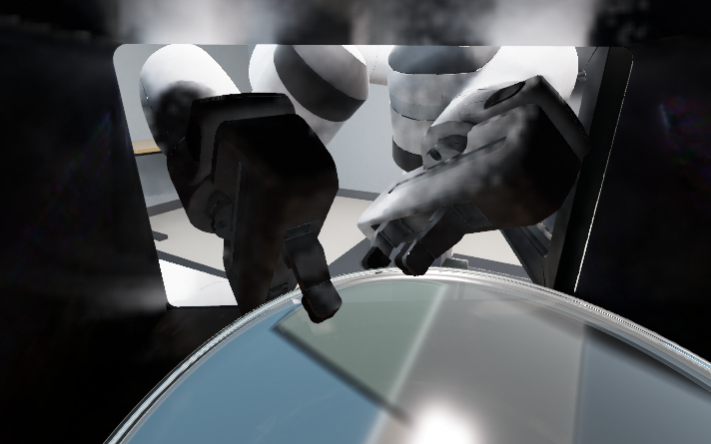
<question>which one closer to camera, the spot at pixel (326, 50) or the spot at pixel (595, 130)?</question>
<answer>Should be the spot at pixel (326, 50).</answer>
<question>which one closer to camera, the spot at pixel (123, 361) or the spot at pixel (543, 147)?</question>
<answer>Should be the spot at pixel (543, 147).</answer>
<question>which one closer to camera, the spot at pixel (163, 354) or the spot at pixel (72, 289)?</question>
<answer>Should be the spot at pixel (72, 289).</answer>
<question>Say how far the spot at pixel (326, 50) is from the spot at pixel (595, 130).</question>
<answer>It comes to 11.0 inches.</answer>
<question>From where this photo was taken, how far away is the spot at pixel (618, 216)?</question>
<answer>Maybe 12.2 inches.</answer>
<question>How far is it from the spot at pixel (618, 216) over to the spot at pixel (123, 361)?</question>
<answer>It comes to 17.5 inches.</answer>
